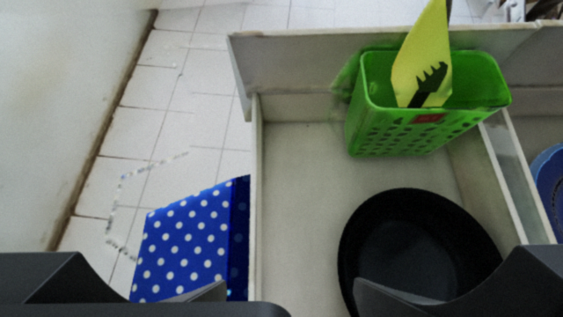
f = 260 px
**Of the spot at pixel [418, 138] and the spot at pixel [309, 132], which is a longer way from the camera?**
the spot at pixel [309, 132]

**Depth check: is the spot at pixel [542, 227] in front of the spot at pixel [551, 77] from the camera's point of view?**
yes

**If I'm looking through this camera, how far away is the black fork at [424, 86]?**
~33.1 cm

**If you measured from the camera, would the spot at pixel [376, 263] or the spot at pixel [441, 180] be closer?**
the spot at pixel [376, 263]

